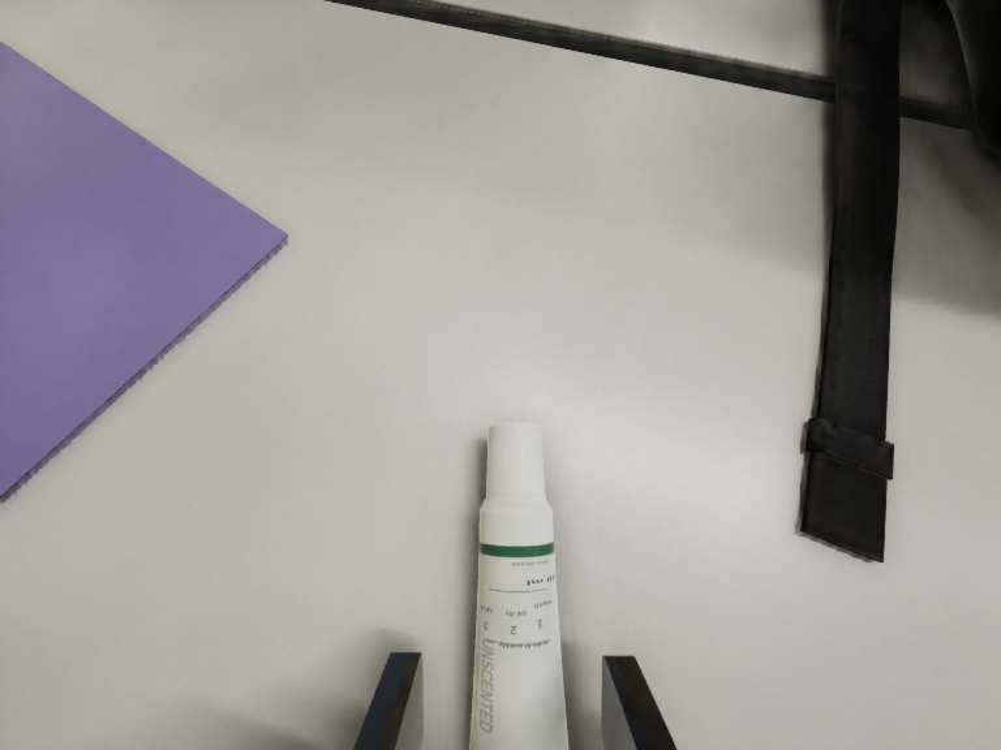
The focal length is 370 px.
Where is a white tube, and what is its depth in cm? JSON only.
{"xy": [516, 583], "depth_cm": 9.8}
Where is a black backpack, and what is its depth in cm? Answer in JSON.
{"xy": [866, 301], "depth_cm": 14.9}
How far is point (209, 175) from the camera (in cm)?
17.7
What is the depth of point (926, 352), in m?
0.14
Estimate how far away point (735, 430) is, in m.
0.14
